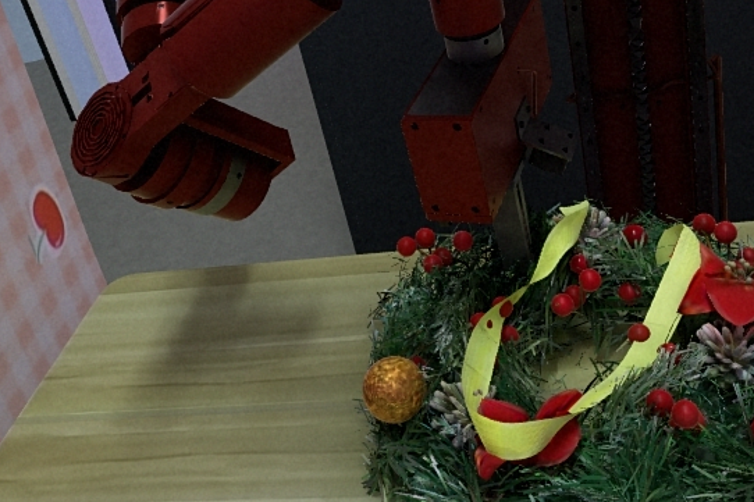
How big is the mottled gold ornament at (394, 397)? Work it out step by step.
Physical span ≈ 3.8 cm
Edge pixels: (394, 356), (394, 422)
Span in pixels = 422 - 356 = 66 px
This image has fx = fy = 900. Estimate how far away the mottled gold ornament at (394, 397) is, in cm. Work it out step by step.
Depth = focal length × physical span / span in pixels = 900 × 3.8 / 66 = 51.8 cm
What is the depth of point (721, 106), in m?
1.04
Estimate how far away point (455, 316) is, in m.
0.58
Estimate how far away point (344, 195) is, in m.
1.83
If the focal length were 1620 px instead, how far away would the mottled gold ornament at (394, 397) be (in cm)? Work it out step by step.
Depth = focal length × physical span / span in pixels = 1620 × 3.8 / 66 = 93.3 cm
